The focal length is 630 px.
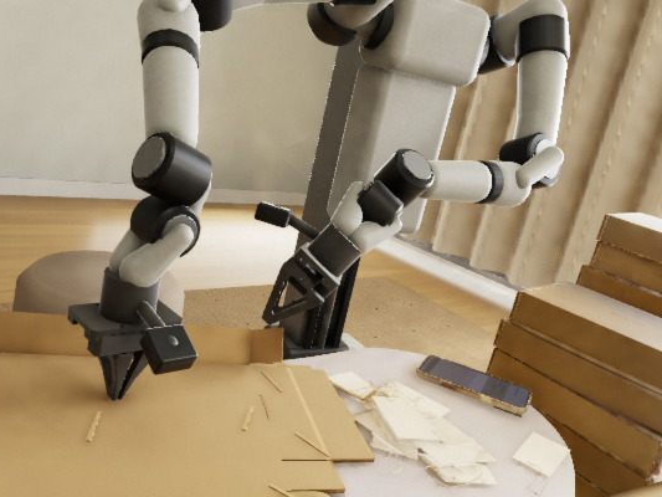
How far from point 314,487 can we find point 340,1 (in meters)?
0.627

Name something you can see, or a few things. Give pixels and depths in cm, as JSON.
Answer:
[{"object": "phone", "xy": [508, 399], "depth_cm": 89.2}]

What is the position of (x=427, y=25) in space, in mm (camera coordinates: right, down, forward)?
(154, -353, 989)

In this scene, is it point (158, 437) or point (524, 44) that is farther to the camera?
point (524, 44)

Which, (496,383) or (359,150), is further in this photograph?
(359,150)

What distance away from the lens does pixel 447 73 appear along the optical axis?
1.043m

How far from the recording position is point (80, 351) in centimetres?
76.4

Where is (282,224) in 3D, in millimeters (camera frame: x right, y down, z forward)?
(-60, -30, 782)

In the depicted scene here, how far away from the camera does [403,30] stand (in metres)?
0.975

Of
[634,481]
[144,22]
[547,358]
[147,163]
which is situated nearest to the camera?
[147,163]

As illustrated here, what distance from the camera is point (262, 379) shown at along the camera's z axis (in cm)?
80.4

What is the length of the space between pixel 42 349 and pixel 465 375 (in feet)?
1.909

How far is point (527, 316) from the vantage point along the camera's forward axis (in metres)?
1.031

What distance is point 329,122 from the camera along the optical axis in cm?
121.9

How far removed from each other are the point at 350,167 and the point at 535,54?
14.09 inches

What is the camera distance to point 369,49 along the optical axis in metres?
1.018

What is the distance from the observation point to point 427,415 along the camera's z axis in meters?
0.810

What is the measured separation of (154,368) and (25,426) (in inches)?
5.82
